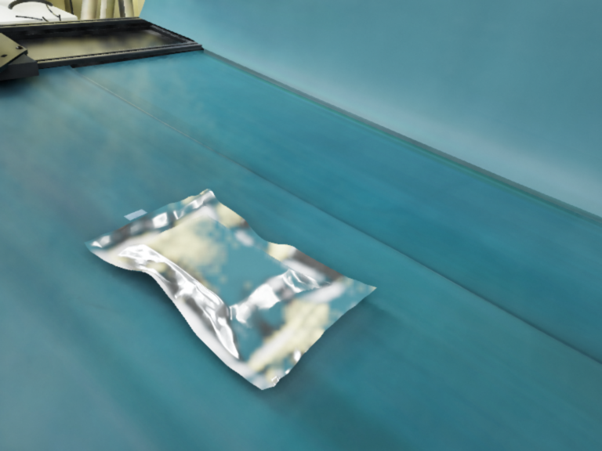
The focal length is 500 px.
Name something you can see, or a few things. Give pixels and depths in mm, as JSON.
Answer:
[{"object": "silver bag", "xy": [245, 303], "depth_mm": 329}]

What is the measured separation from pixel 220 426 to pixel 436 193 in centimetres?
35.6

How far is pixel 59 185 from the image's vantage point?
17.36 inches

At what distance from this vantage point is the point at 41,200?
1.374ft

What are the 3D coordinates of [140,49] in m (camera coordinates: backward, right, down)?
(-0.774, -0.248, -0.273)

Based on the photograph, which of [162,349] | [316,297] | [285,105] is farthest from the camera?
[285,105]

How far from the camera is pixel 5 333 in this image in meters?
0.299

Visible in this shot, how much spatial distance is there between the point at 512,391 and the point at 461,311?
73 mm

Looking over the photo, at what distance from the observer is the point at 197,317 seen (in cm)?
32.0

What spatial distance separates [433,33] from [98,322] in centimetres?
50.0

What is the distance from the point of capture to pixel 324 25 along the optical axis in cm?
69.6

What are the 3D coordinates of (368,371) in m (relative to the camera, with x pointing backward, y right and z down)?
(-0.314, 0.042, 0.092)

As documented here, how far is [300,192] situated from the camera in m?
0.494

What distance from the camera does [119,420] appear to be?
26.2cm

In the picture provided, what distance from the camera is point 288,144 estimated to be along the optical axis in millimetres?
585

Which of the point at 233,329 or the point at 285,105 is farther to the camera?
the point at 285,105

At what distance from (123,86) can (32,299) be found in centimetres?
41.7

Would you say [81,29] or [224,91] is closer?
[224,91]
